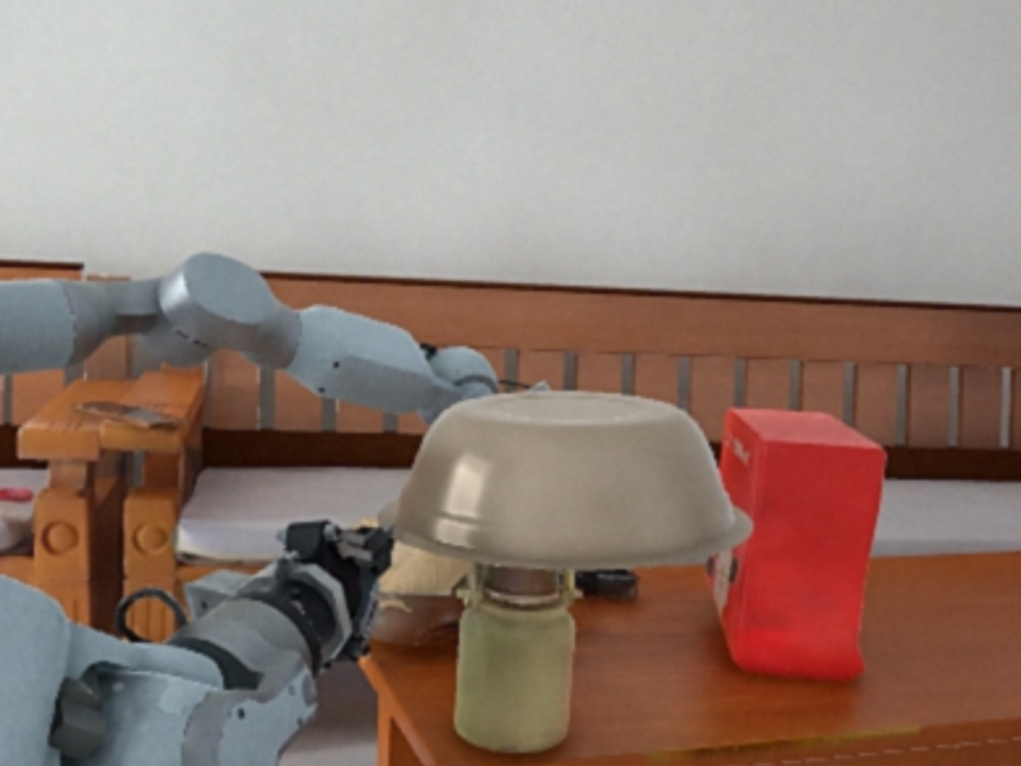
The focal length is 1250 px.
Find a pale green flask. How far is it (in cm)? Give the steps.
Pixel: (505, 678)
Opposite edges: (507, 752), (518, 603)
Size in pixels = √((518 − 507)² + (752 − 603)²) = 149 px
True size ≈ 13.5 cm
Depth = focal length × true size ÷ size in pixels = 1250 × 13.5 ÷ 149 = 113.3 cm
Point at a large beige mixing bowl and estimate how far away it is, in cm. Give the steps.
Pixel: (570, 486)
Opposite edges: (407, 480), (721, 480)
Size in pixels = 721 − 407 = 314 px
True size ≈ 21.4 cm
Depth = focal length × true size ÷ size in pixels = 1250 × 21.4 ÷ 314 = 85.2 cm
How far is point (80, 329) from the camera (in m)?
1.192
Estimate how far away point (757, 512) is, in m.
1.317
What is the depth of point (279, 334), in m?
1.351
